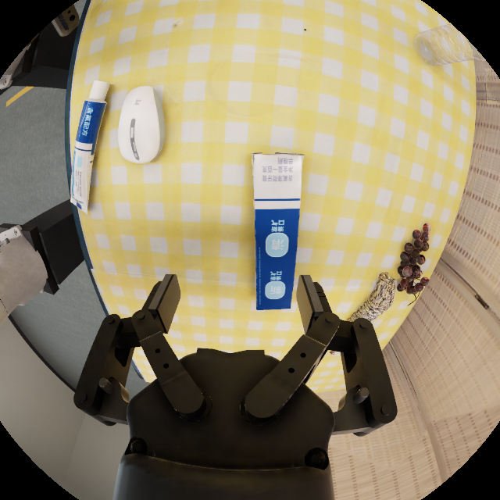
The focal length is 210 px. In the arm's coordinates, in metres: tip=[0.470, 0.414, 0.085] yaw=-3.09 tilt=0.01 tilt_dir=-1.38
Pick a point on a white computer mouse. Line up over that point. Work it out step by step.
White computer mouse: at (148, 137)
Where the gripper would land: (243, 212)
Gap right in the image ≈ -0.109 m
Gap up in the image ≈ 0.110 m
Image right, in the arm's axes = (cos(yaw), sin(yaw)) = (cos(-3.09), sin(-3.09)) = (-0.999, -0.052)
Image up, in the arm's axes = (-sin(yaw), cos(yaw)) = (0.052, -0.999)
Move = gap right * image right + gap up * image up = -0.109 * (-0.999, -0.052) + 0.110 * (0.052, -0.999) = (0.115, -0.104) m
Goal = tip + move = (0.470, 0.414) + (0.115, -0.104) = (0.585, 0.310) m
Distance to move = sqrt(0.115^2 + (-0.104)^2) = 0.155 m
Lined up already (within 0.02 m)? 0.155 >= 0.02, so no
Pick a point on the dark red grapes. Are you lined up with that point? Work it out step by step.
Dark red grapes: at (416, 256)
Where the gripper would land: (243, 212)
Gap right in the image ≈ 0.294 m
Gap up in the image ≈ -0.054 m
Image right, in the arm's axes = (cos(yaw), sin(yaw)) = (cos(-3.09), sin(-3.09)) = (-0.999, -0.052)
Image up, in the arm's axes = (-sin(yaw), cos(yaw)) = (0.052, -0.999)
Move = gap right * image right + gap up * image up = 0.294 * (-0.999, -0.052) + (-0.054) * (0.052, -0.999) = (-0.297, 0.039) m
Goal = tip + move = (0.470, 0.414) + (-0.297, 0.039) = (0.173, 0.453) m
Distance to move = sqrt((-0.297)^2 + 0.039^2) = 0.300 m
Lined up (within 0.02 m)? 0.300 >= 0.02, so no
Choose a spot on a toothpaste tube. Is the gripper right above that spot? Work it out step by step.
Toothpaste tube: at (87, 152)
Where the gripper would land: (243, 212)
Gap right in the image ≈ -0.211 m
Gap up in the image ≈ 0.109 m
Image right, in the arm's axes = (cos(yaw), sin(yaw)) = (cos(-3.09), sin(-3.09)) = (-0.999, -0.052)
Image up, in the arm's axes = (-sin(yaw), cos(yaw)) = (0.052, -0.999)
Move = gap right * image right + gap up * image up = -0.211 * (-0.999, -0.052) + 0.109 * (0.052, -0.999) = (0.216, -0.098) m
Goal = tip + move = (0.470, 0.414) + (0.216, -0.098) = (0.686, 0.316) m
Distance to move = sqrt(0.216^2 + (-0.098)^2) = 0.237 m
Lined up (within 0.02 m)? 0.237 >= 0.02, so no
